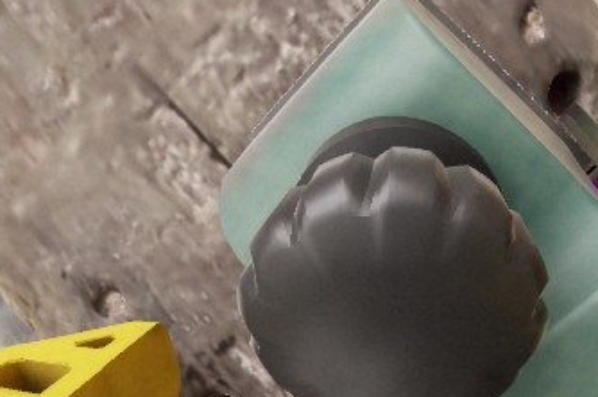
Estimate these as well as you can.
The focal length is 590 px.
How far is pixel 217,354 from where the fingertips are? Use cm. 14.1cm.
